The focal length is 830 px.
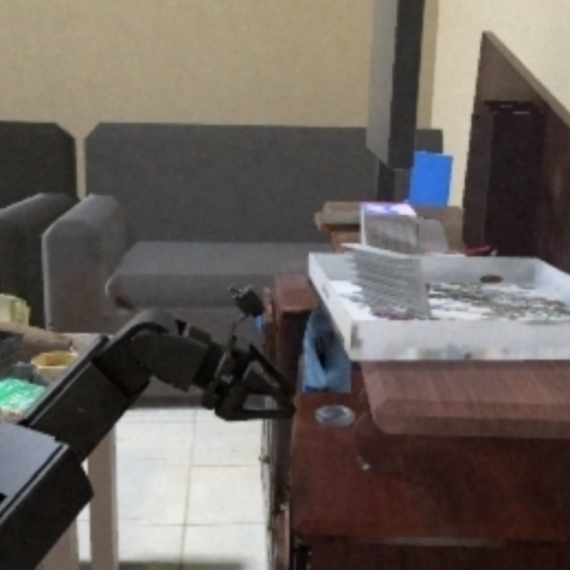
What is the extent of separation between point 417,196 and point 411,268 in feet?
4.235

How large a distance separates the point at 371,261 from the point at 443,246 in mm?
252

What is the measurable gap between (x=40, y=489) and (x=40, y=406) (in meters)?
0.107

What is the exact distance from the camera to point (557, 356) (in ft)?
2.538

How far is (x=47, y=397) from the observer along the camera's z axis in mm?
883

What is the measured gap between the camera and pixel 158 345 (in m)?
0.923

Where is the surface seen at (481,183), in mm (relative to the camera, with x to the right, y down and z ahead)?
(300, -155, 1251)

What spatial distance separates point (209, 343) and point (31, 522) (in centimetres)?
26.9

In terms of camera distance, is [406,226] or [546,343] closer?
[546,343]

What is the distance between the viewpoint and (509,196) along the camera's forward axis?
3.944 feet

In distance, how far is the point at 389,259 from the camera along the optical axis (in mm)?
924

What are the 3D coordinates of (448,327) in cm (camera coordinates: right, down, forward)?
(15.2, 3.9, 75.9)

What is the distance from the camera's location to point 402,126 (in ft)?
4.044

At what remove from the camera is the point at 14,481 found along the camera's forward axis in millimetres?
795

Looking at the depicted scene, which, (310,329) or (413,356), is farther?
(310,329)

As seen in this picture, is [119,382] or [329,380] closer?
[119,382]

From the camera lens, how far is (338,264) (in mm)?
1041
